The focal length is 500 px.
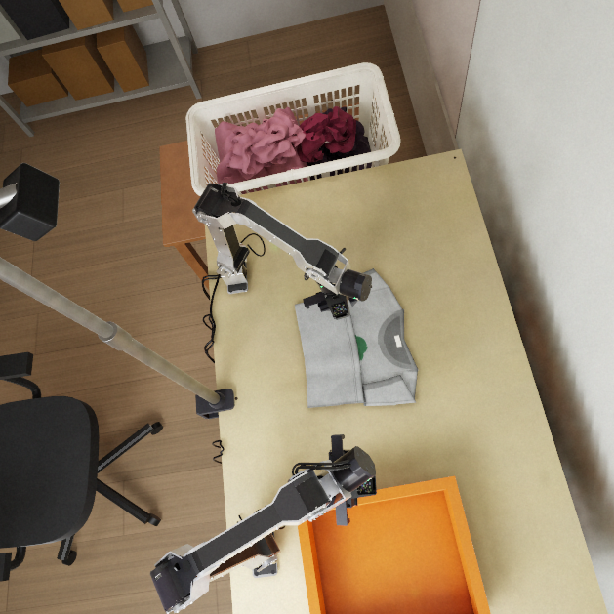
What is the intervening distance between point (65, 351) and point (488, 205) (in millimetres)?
1942

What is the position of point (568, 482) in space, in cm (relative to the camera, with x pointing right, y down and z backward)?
(74.3, 49.9, -139.1)

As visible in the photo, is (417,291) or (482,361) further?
(417,291)

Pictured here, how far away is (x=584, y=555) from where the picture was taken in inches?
39.54

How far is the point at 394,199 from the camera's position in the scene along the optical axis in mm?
1405

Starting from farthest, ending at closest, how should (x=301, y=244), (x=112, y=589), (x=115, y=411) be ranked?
(x=115, y=411), (x=112, y=589), (x=301, y=244)

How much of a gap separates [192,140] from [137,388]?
1.177 metres

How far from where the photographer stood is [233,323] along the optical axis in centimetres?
132.9

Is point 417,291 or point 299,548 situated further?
point 417,291

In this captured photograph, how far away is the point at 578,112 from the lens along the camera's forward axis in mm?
1020

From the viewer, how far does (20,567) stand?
1986 mm

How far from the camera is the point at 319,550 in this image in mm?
1078

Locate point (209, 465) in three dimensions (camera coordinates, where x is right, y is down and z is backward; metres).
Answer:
(-0.403, 0.654, -2.037)

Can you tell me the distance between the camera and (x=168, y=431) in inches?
83.39

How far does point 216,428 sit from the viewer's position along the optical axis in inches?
82.44

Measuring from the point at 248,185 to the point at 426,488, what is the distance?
0.936 metres

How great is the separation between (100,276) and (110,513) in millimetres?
1122

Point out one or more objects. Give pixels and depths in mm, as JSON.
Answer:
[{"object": "white laundry basket", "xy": [374, 76], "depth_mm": 1544}, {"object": "tub", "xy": [403, 538], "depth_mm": 1062}]
